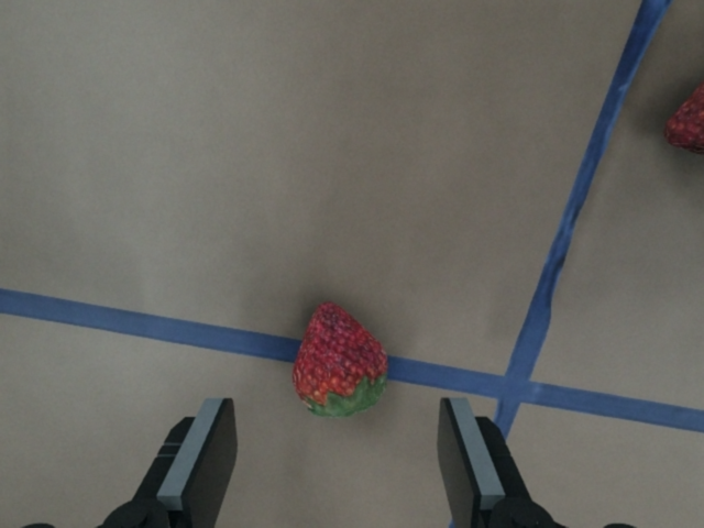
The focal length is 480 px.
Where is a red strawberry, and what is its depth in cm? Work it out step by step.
Pixel: (330, 354)
Opposite edges: (317, 415), (361, 326)
Apparent span = sqrt((361 - 317)^2 + (415 - 326)^2) = 99 px
True span ≈ 3.2 cm
Depth = focal length * true span / apparent span = 480 * 3.2 / 99 = 15.5 cm
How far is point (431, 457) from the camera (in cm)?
19.7
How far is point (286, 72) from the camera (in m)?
0.147
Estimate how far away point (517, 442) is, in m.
0.195
